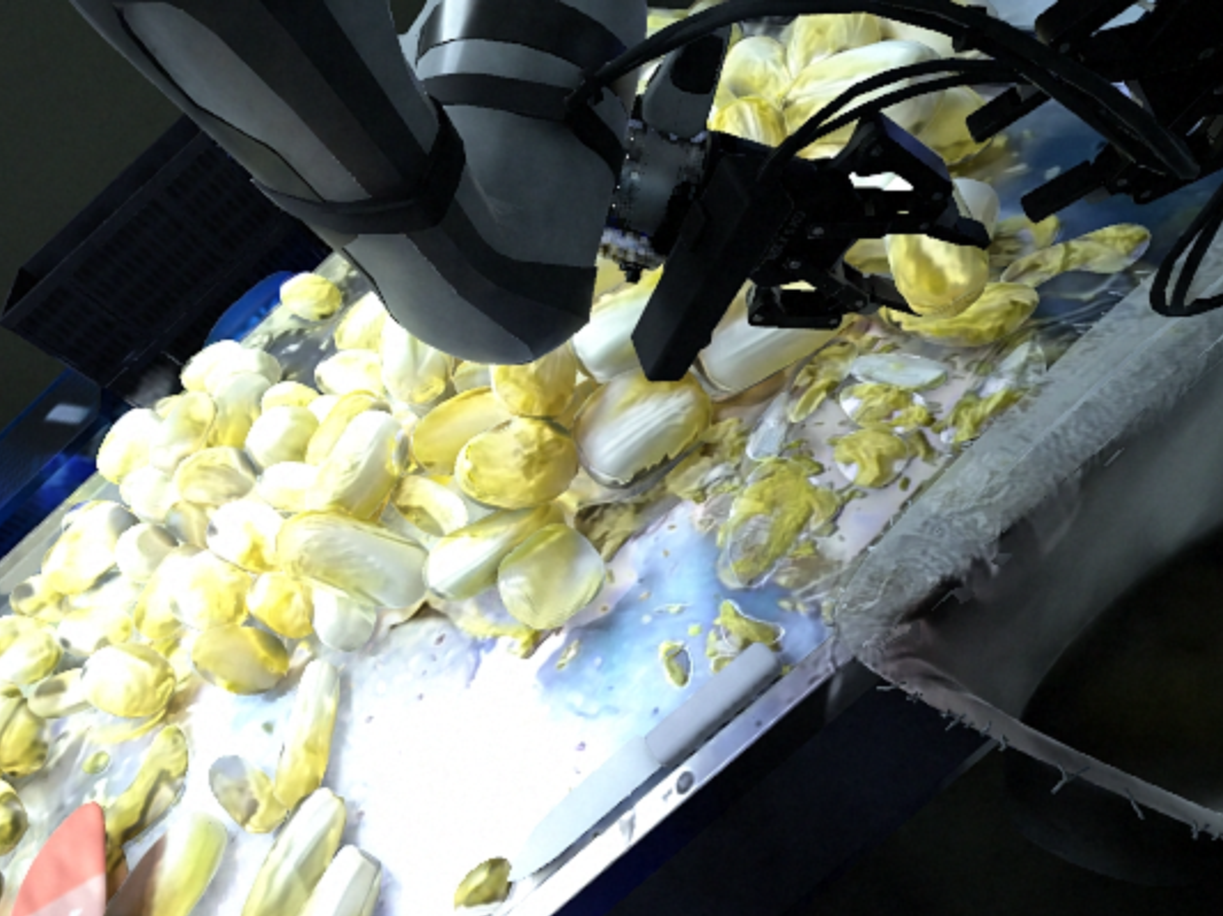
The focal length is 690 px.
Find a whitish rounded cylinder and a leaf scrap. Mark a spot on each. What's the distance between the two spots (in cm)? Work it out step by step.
Whitish rounded cylinder: at (944, 292), depth: about 39.7 cm
Leaf scrap: at (836, 359), depth: about 57.0 cm
Gap in the image plane: about 2.1 cm
Depth gap = 57.0 - 39.7 = 17.3 cm
Distance = sqrt(gap in the image plane^2 + depth gap^2) = sqrt(2.1^2 + 17.3^2) = 17.4 cm
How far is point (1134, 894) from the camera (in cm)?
88.2
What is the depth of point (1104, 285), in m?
0.496
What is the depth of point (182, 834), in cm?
60.5
